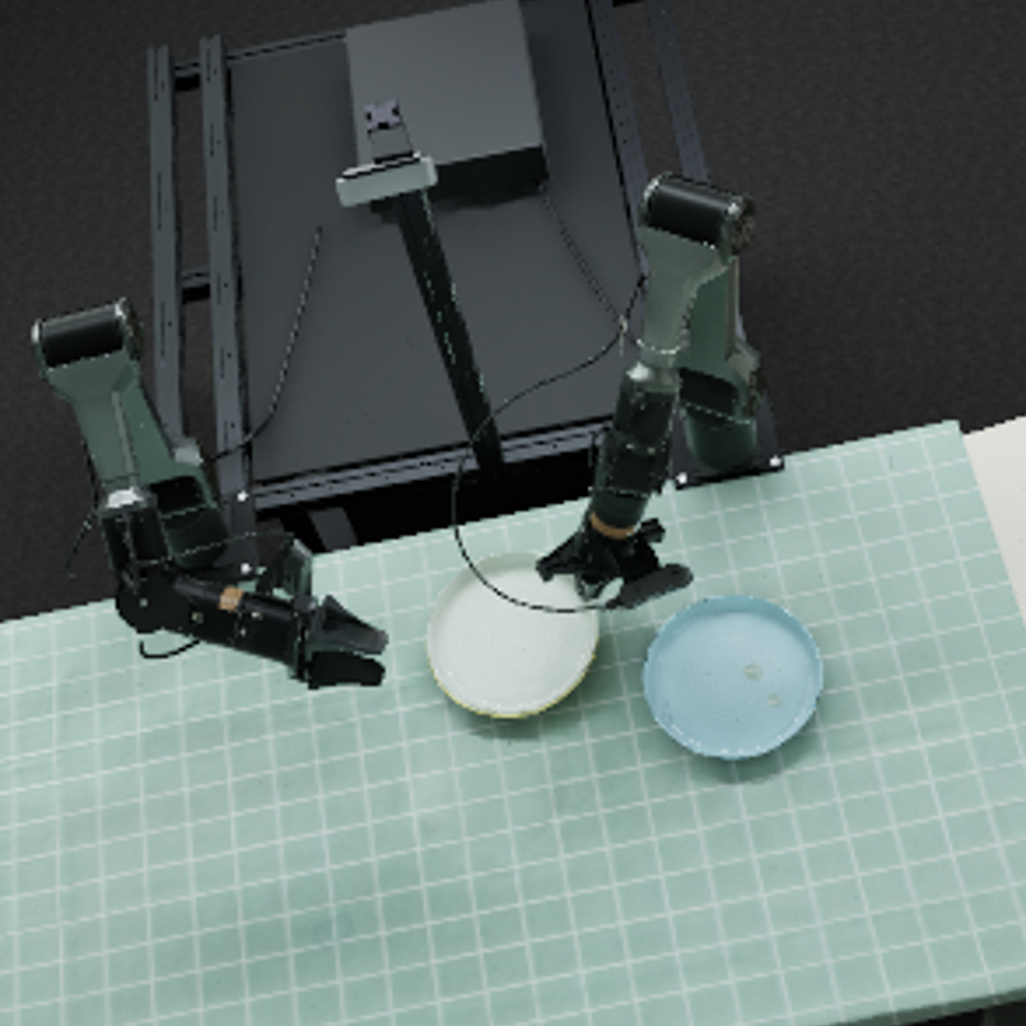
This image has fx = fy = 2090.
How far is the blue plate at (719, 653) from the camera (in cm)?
221.3
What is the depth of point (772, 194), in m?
3.472
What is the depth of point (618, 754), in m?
2.149
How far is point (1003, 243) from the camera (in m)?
3.347
